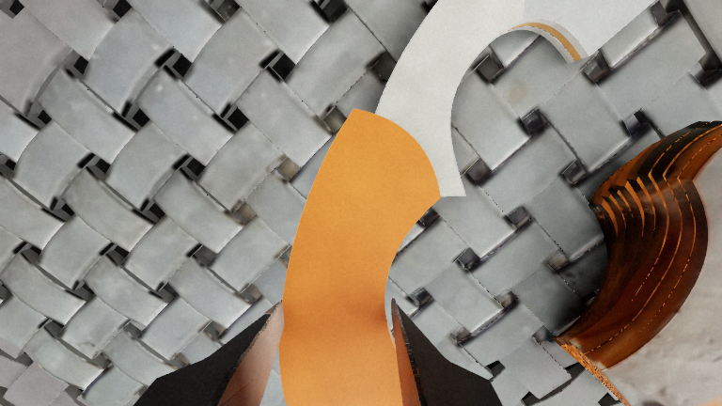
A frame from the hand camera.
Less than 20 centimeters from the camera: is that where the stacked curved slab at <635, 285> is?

yep

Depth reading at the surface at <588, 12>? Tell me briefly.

Close to 10.7 centimeters.

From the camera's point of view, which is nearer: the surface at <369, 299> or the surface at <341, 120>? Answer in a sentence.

I'd say the surface at <369, 299>.

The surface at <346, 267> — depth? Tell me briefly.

Depth: 7.2 centimeters.

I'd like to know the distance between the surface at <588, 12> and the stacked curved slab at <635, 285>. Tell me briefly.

Around 11.3 centimeters, point to point.

